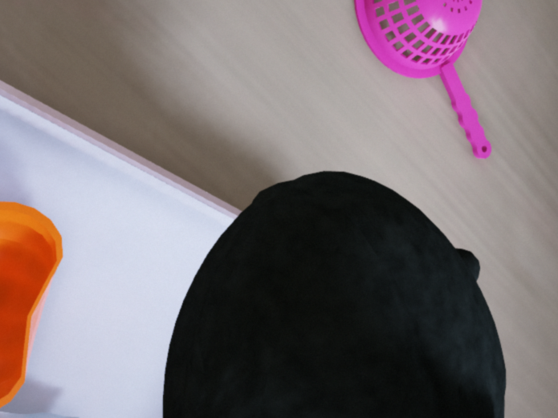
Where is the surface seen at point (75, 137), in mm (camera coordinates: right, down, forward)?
(-63, -22, 161)

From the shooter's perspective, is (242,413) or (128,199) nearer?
(242,413)

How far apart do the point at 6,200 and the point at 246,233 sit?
5.59 inches

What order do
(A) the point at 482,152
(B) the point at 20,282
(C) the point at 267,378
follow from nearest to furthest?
(C) the point at 267,378
(B) the point at 20,282
(A) the point at 482,152

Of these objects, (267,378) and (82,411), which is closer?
(267,378)

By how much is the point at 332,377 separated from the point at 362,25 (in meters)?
0.215

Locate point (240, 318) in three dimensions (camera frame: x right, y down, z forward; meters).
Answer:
(-0.006, 0.017, 0.081)

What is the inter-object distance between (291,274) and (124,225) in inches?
5.74

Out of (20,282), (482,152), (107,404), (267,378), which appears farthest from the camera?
(482,152)

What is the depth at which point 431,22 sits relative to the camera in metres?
0.241

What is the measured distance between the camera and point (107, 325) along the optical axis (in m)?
0.211

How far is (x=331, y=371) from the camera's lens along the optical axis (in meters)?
0.076

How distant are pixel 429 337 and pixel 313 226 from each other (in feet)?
0.083

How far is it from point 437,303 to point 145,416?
0.568ft

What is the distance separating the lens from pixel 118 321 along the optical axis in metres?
0.212

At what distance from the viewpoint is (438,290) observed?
8.6cm

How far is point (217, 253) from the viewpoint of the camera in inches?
3.69

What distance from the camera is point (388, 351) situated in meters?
0.077

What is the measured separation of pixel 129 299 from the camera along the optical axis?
8.42 inches

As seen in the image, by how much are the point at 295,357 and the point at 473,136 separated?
0.794 feet

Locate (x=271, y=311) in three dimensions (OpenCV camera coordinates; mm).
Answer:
(-1, 16, 79)

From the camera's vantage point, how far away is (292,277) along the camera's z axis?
0.080m
